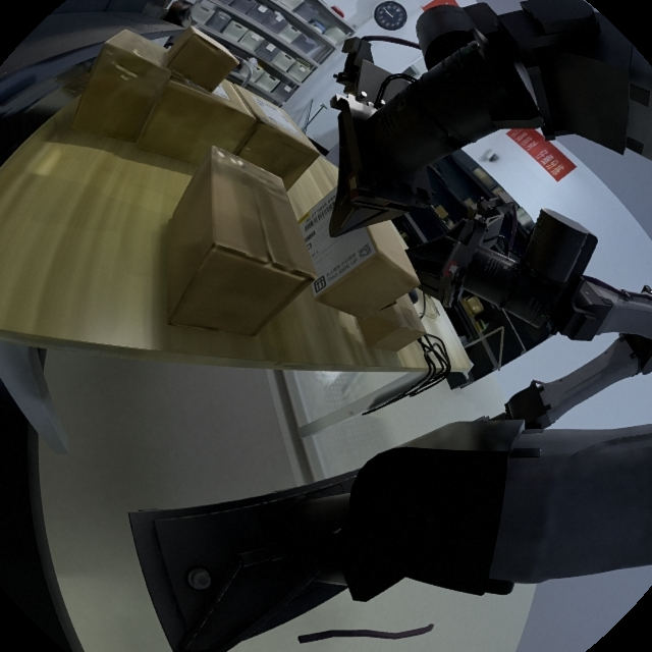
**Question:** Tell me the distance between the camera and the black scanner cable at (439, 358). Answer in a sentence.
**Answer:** I'd estimate 53.7 centimetres.

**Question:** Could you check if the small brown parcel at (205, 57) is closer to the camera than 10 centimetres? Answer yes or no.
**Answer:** no

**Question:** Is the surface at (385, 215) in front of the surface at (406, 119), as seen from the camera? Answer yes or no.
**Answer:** no

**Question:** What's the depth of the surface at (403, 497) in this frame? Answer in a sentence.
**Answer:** I'd estimate 8.3 centimetres.

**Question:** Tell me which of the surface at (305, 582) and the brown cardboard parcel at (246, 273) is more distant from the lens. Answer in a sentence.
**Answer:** I think the brown cardboard parcel at (246, 273).

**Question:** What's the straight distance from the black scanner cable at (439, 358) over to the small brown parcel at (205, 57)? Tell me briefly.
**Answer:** Around 62.5 centimetres, point to point.

